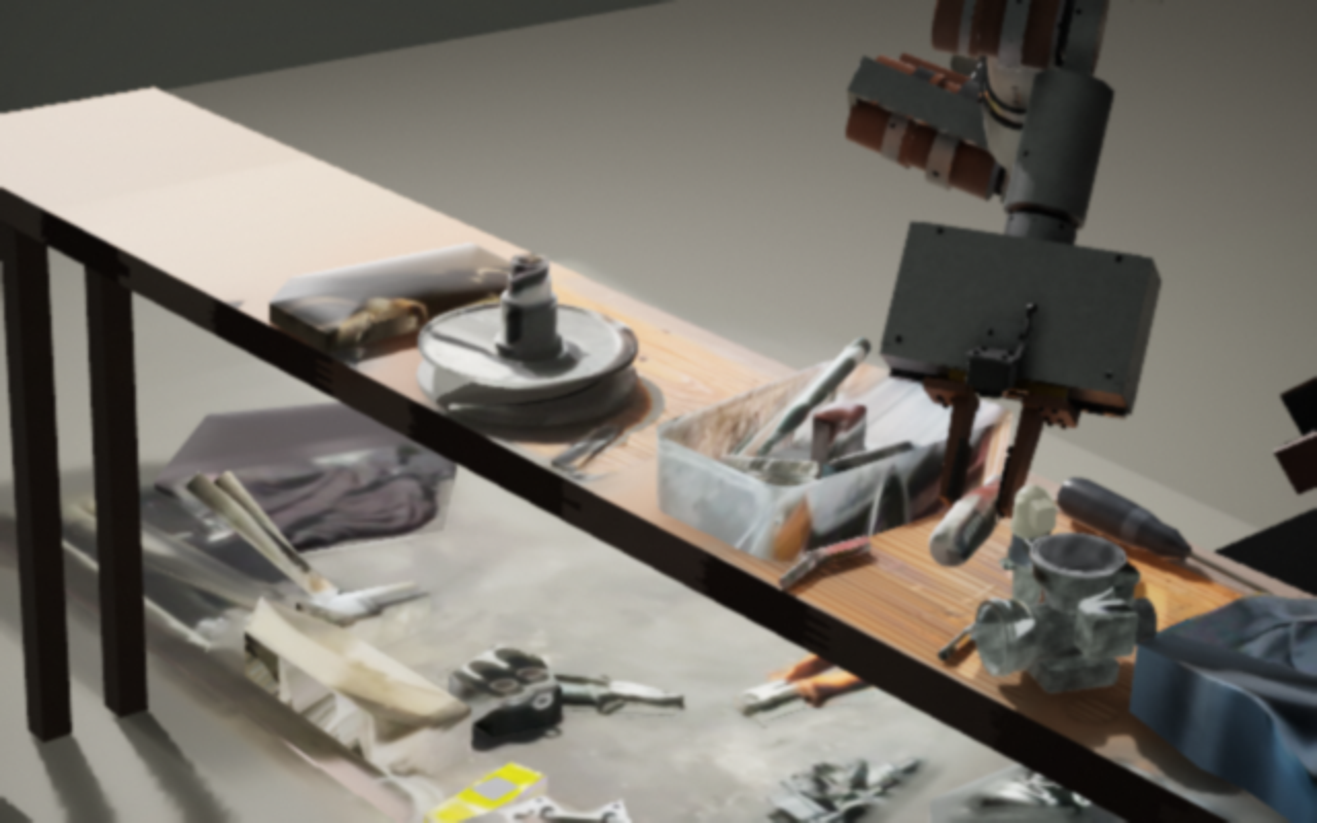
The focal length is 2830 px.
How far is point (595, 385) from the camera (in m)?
1.904
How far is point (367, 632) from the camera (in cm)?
280.2
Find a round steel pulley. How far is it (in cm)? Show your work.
Position in the image: (474, 377)
Edge pixels: (418, 338), (637, 338)
Size in pixels = 637 − 418 = 219 px
Actual size ≈ 14.9 cm
Distance from the camera = focal length × actual size ÷ size in pixels = 2830 × 14.9 ÷ 219 = 192.5 cm
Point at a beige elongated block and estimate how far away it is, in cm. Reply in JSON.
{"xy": [379, 723], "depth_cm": 259.2}
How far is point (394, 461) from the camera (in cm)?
318.4
